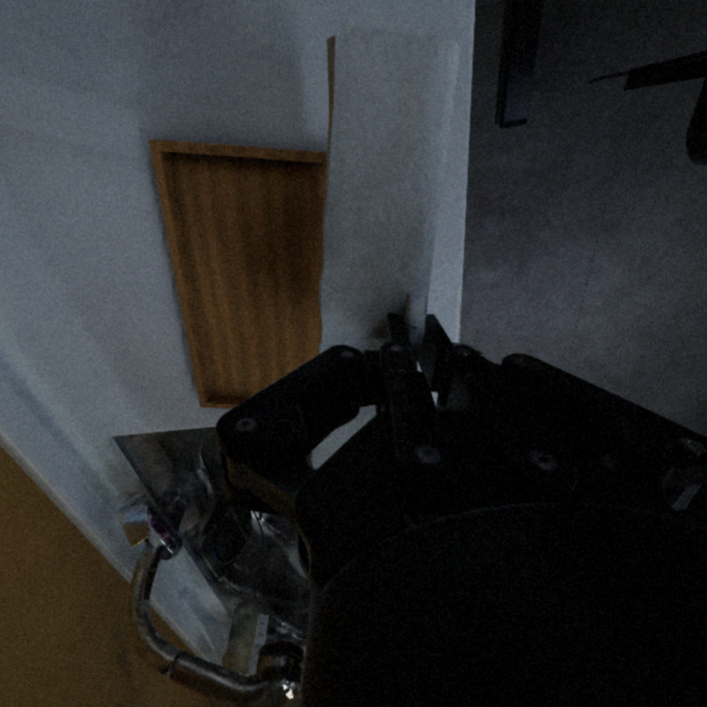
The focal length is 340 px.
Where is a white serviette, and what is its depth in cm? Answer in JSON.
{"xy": [408, 85], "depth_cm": 11.9}
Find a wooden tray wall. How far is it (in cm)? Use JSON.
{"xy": [265, 151], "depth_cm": 29.7}
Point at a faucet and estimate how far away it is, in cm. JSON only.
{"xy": [162, 540], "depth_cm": 55.9}
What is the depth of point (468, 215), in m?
1.143
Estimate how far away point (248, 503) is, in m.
0.093
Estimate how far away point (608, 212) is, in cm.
112.9
